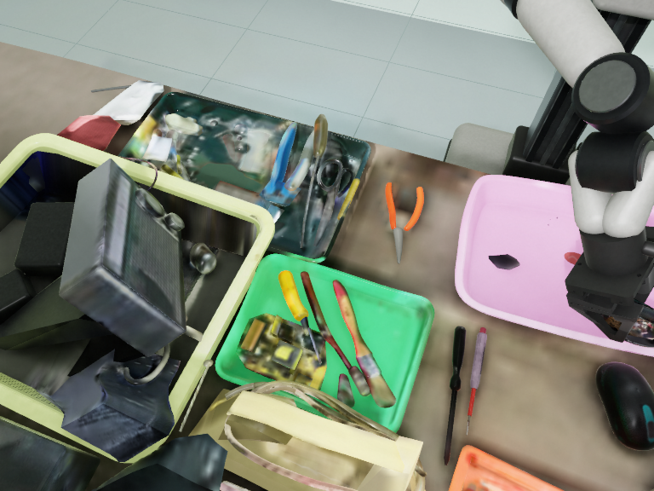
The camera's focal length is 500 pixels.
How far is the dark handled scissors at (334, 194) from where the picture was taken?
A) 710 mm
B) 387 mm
A)
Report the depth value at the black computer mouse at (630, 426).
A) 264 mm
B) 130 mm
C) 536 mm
C)
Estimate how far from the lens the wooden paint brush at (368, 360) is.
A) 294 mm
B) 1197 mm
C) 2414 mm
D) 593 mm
D)
